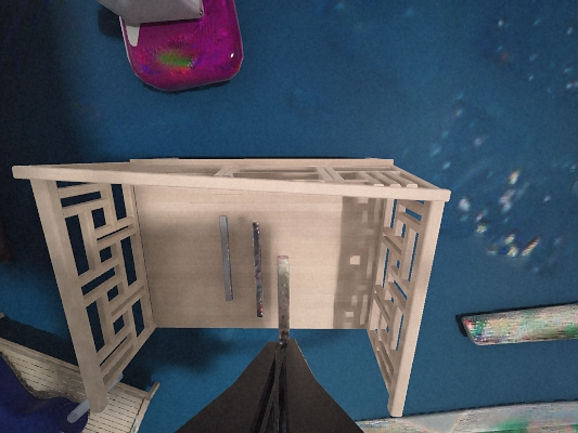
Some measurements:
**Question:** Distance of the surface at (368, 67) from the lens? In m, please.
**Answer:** 0.169 m.

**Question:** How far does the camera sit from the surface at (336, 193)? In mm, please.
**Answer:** About 86 mm.

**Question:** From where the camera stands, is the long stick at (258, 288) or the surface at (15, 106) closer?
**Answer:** I'd say the long stick at (258, 288).

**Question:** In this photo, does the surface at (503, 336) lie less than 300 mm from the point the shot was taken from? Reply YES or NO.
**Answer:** YES

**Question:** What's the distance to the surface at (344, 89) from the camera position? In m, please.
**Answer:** Maybe 0.173 m.

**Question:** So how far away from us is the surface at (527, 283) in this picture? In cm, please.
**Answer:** 20.0 cm, roughly.

